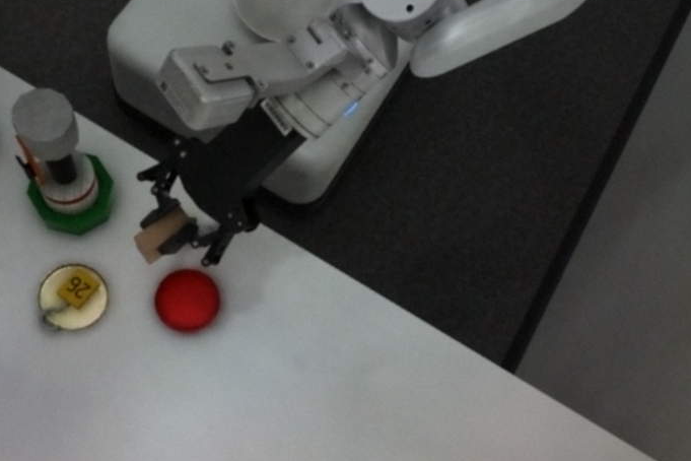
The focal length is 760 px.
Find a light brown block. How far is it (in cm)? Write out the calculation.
Pixel: (146, 239)
Opposite edges: (139, 251), (189, 218)
Size in pixels = √((189 − 139)² + (251 − 218)²) = 60 px
Physical size ≈ 4.8 cm
Distance from the camera = focal length × physical size / size in pixels = 760 × 4.8 / 60 = 60.8 cm
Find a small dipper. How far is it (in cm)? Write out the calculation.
Pixel: (50, 110)
Opposite edges: (17, 139), (79, 133)
Size in pixels = √((79 − 17)² + (139 − 133)²) = 62 px
Physical size ≈ 4.8 cm
Distance from the camera = focal length × physical size / size in pixels = 760 × 4.8 / 62 = 58.8 cm
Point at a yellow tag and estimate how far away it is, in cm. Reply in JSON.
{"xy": [79, 281], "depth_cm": 73.2}
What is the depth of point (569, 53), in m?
1.80
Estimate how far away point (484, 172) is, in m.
1.68
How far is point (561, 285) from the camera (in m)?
1.52
